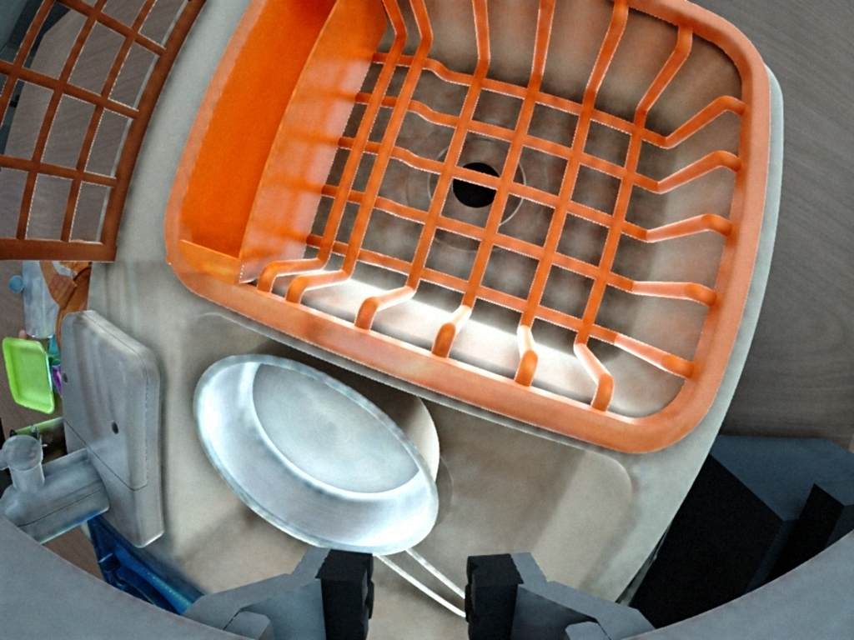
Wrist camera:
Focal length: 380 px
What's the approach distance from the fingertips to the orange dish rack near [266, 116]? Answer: 1.5 centimeters
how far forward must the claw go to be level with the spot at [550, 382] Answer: 0.7 centimeters
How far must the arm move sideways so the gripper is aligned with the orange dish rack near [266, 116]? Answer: left: 5.4 centimeters
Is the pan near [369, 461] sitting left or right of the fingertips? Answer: left
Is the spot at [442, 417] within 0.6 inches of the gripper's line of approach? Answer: no
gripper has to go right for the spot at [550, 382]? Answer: yes
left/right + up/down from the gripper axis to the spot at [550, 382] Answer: right: 3.3 centimeters, up: 4.8 centimeters
